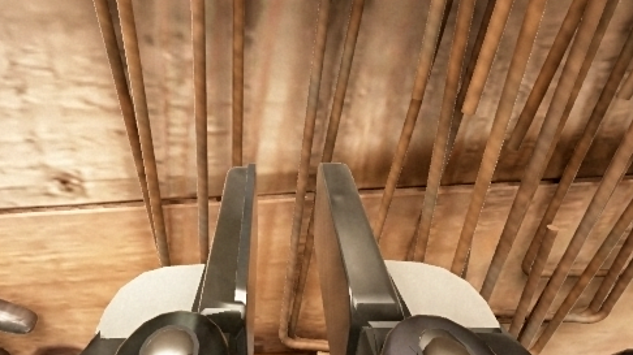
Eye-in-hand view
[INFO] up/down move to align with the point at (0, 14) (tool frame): 1.4 in up
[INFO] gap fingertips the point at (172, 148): 2.4 in
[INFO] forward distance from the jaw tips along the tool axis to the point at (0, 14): 1.7 in
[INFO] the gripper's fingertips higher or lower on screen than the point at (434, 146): lower
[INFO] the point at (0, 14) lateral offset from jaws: 3.3 in to the left
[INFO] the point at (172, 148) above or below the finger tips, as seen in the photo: above
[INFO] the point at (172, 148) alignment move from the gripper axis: 1.5 in to the left, 0.4 in down
